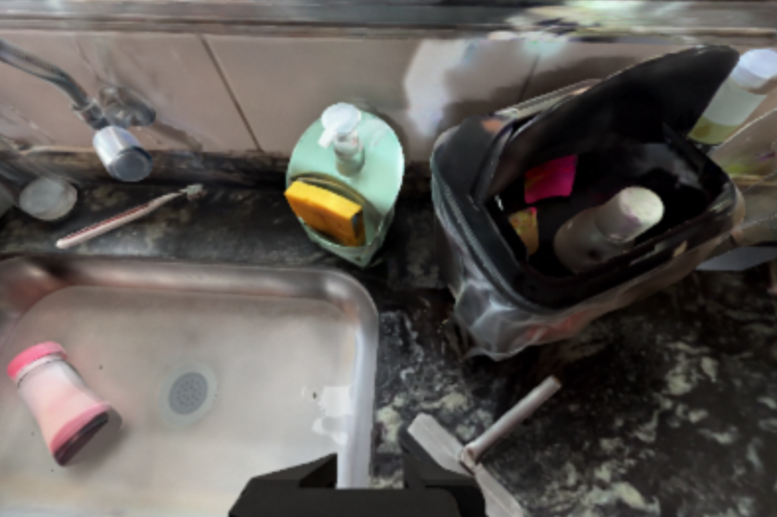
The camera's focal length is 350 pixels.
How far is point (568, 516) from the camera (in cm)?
33.5
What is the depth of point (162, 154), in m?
0.465
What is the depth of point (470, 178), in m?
0.226
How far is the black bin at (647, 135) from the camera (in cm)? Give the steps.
Actual size ≈ 19.0 cm
Edge pixels: (557, 91), (626, 305)
Size in the image = √((626 − 557)² + (305 − 91)²) = 225 px
Depth = focal length × actual size / size in the image = 350 × 19.0 / 225 = 29.6 cm
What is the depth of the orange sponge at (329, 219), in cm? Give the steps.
Actual size ≈ 9.5 cm
Edge pixels: (285, 197), (366, 238)
Size in the image = √((366 − 285)² + (238 − 197)²) = 91 px
Depth = focal length × actual size / size in the image = 350 × 9.5 / 91 = 36.5 cm
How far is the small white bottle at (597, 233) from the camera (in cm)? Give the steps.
Actual size ≈ 8.7 cm
Edge pixels: (556, 256), (660, 201)
Size in the image = √((660 − 556)² + (256 − 201)²) = 118 px
Depth = focal length × actual size / size in the image = 350 × 8.7 / 118 = 25.8 cm
